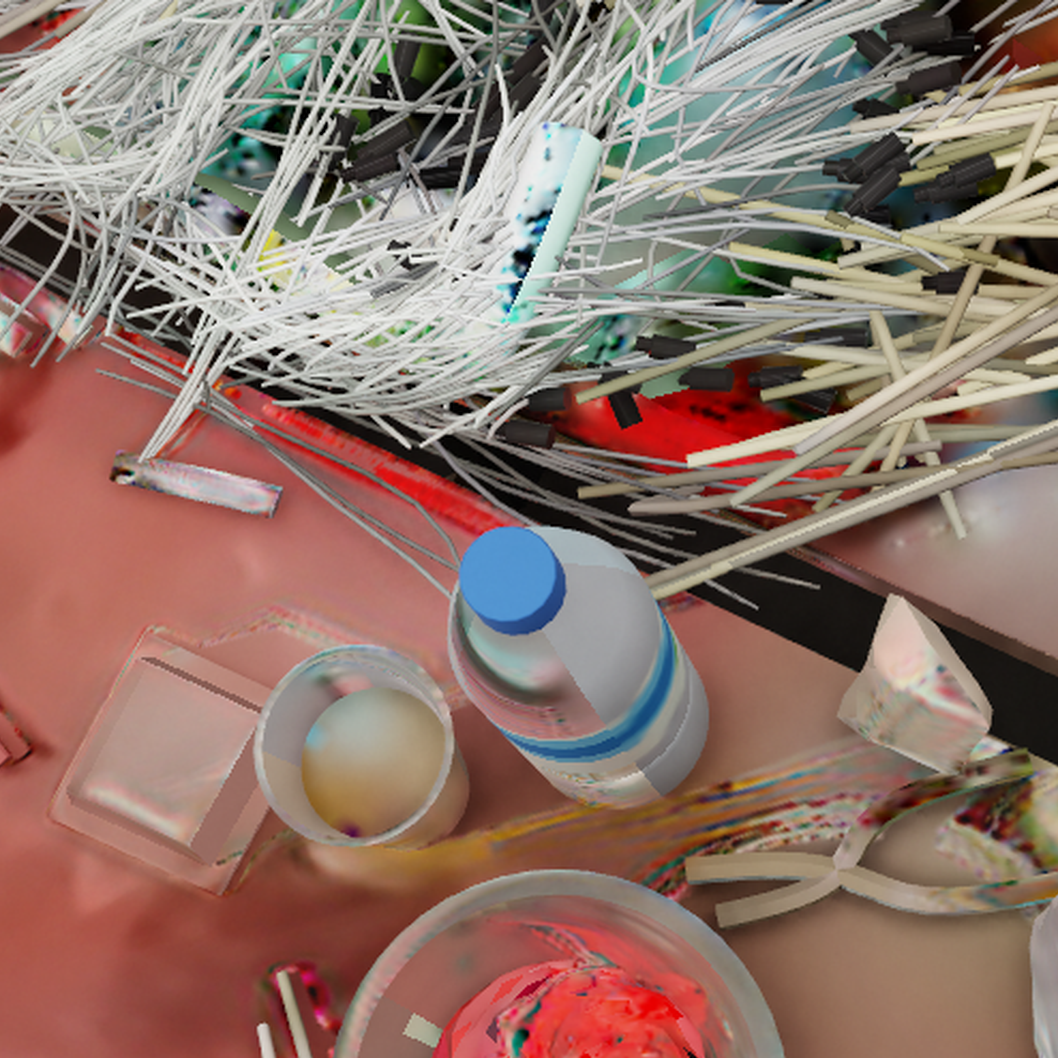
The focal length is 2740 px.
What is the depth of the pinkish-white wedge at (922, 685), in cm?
92.7
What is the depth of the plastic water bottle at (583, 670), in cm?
87.7
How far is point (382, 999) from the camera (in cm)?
97.6
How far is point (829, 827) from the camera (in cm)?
99.3
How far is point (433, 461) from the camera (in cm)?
176.2
